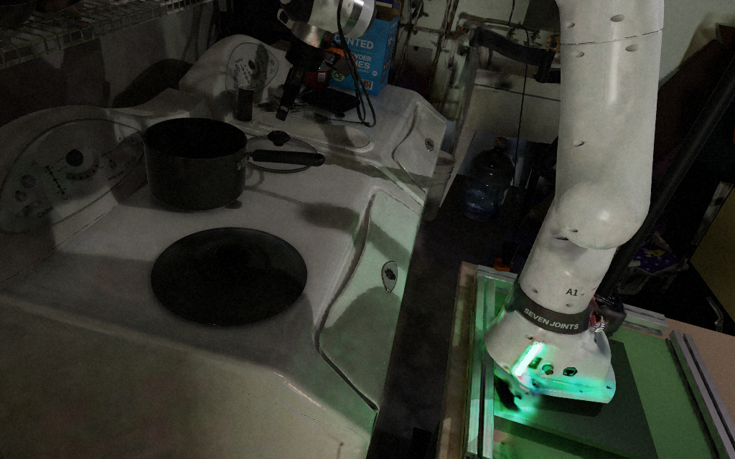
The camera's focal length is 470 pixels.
### Say the depth of the water jug at (488, 185). Use mm. Leave out the unit.
2669

### Which is closer: the black pot at (186, 149), the surface at (629, 442)?
surface at (629, 442)

### which is nearer, the surface at (441, 161) or the surface at (46, 349)
surface at (46, 349)

### What is the range offset of the surface at (410, 207) behind the surface at (647, 170) (mm)? Leave out the unit.
606

### The black round pan lid at (260, 271) is how far from the camera (mm)? Leave out the unit.
763

